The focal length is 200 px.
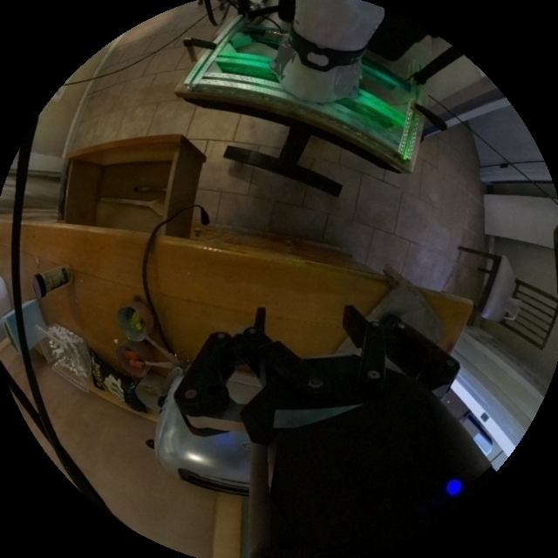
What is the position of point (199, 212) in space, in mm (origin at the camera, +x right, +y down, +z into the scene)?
(-457, -382, 1044)

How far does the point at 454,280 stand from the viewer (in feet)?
4.105

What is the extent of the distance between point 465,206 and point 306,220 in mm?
1430

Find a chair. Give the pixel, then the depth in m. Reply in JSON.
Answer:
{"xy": [499, 287], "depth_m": 0.756}

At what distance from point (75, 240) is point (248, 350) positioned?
1.297ft

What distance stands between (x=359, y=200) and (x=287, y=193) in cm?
43.5

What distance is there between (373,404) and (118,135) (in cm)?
176.1

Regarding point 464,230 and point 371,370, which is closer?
point 371,370

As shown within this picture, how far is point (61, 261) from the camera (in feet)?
0.778

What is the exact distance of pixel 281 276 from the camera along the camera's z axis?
267 mm

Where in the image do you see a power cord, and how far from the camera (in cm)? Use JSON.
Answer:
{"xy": [204, 215], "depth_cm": 43.4}

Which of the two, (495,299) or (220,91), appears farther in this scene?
(495,299)

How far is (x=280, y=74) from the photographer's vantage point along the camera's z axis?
0.235 metres

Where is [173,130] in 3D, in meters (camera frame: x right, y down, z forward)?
(-0.659, -0.925, 0.882)

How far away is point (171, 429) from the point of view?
17.8 centimetres

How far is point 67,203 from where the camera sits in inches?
11.87

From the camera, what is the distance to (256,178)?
39.80 inches

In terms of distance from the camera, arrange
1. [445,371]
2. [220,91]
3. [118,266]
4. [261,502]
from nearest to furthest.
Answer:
[261,502], [445,371], [118,266], [220,91]

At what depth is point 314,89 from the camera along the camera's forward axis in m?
0.235
